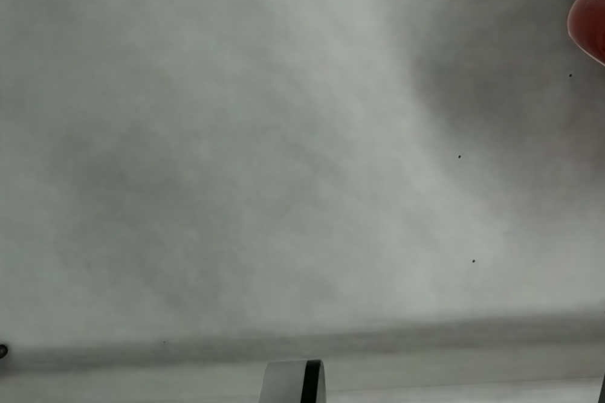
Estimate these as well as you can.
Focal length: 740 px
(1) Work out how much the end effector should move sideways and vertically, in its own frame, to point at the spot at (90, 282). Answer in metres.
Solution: Left 0.103 m, then down 0.078 m
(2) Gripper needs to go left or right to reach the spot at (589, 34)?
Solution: Right
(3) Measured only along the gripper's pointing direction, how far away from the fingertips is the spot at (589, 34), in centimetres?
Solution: 7.4 cm
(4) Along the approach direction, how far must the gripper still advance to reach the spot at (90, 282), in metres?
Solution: 0.113 m
